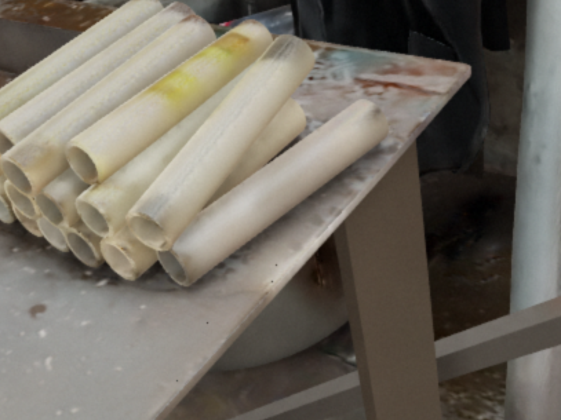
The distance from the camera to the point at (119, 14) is 45.9 cm.
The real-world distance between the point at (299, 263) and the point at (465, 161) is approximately 74.5 cm.
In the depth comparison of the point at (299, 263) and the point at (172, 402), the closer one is the point at (172, 402).
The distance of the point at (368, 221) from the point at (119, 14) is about 17.2 cm.
